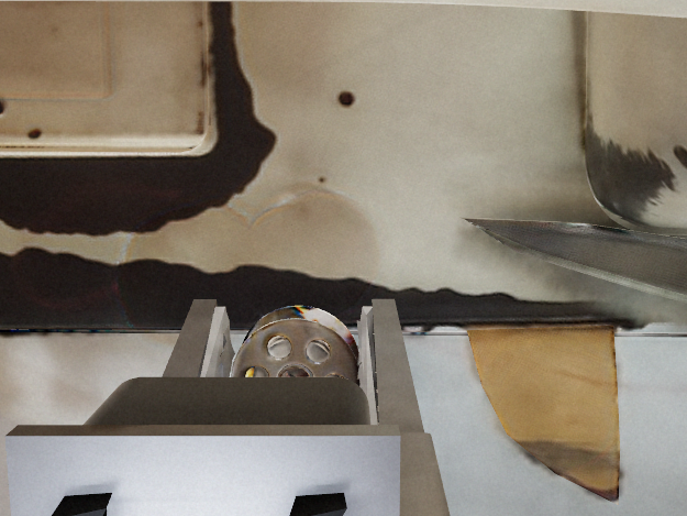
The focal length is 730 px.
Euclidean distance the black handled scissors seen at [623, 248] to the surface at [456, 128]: 4.8 cm
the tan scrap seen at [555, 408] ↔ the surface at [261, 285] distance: 8.0 cm
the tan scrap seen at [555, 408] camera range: 18.1 cm
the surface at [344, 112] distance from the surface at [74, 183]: 6.7 cm
